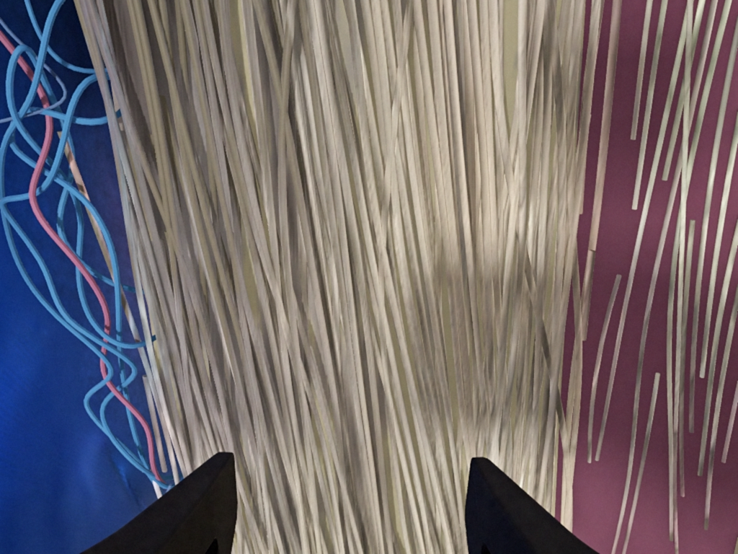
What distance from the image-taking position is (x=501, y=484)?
0.313 ft

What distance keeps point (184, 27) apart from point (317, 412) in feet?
0.48

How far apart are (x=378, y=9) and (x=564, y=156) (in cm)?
7.7

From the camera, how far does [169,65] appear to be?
0.624 ft

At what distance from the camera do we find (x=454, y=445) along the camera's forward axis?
0.25 meters

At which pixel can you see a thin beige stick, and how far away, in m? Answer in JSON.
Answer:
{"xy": [619, 339], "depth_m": 0.236}

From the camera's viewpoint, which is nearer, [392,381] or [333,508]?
[392,381]

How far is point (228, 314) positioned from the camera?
0.772 ft

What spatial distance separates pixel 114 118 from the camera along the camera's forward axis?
0.20 metres

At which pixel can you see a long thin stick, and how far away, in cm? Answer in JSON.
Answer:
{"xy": [508, 406], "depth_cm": 24.4}

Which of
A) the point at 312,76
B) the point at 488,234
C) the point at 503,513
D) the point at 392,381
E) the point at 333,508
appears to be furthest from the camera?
the point at 333,508

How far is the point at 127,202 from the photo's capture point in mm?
212

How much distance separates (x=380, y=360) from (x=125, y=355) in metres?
0.10

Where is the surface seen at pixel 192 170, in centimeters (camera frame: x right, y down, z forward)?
(-5.8, -3.5, 20.4)

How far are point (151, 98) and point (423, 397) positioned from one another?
15.0 centimetres

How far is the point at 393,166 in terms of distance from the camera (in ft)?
0.68

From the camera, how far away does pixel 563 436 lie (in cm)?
25.1

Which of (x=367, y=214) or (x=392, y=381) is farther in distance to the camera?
(x=392, y=381)

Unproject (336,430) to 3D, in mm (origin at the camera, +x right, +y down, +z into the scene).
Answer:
(-13, 62, 248)
